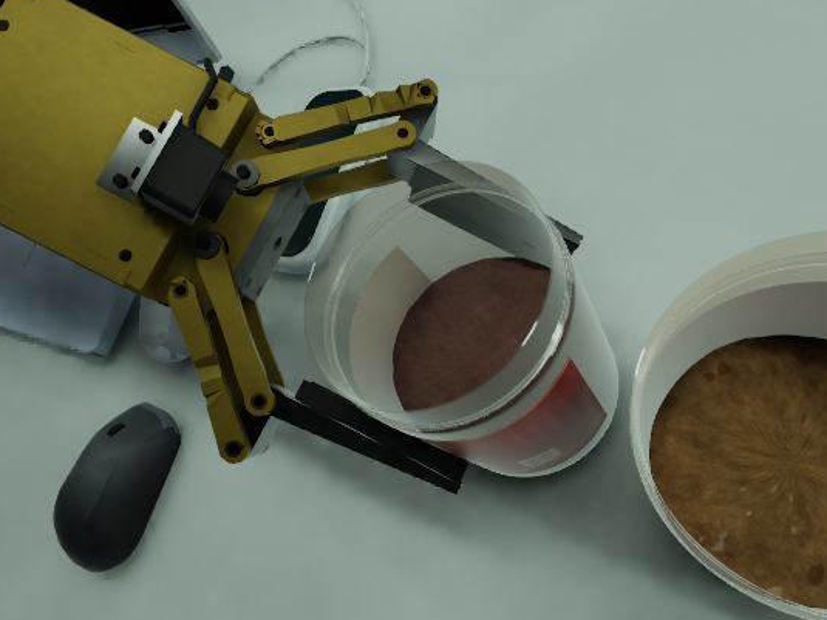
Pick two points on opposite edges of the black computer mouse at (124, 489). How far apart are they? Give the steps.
Real size ≈ 5.1 cm
Opposite edges: (74, 464), (155, 505)
Size in the image = sqrt((155 - 74)^2 + (505 - 464)^2) = 91 px
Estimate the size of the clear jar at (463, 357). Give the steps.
Real size ≈ 12.0 cm
Opposite edges: (386, 180), (515, 475)
Size in the image = sqrt((515 - 386)^2 + (475 - 180)^2) = 322 px
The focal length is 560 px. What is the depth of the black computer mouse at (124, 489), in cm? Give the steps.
Distance = focal length * real size / size in the image = 560 * 5.1 / 91 = 31.4 cm
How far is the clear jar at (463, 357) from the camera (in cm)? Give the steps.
Distance = focal length * real size / size in the image = 560 * 12.0 / 322 = 20.9 cm
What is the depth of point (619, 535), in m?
0.228
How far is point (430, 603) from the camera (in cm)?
25.3
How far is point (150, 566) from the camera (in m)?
0.330
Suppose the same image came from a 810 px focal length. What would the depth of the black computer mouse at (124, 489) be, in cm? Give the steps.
Distance = focal length * real size / size in the image = 810 * 5.1 / 91 = 45.4 cm
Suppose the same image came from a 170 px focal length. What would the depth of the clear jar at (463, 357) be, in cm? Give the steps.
Distance = focal length * real size / size in the image = 170 * 12.0 / 322 = 6.3 cm
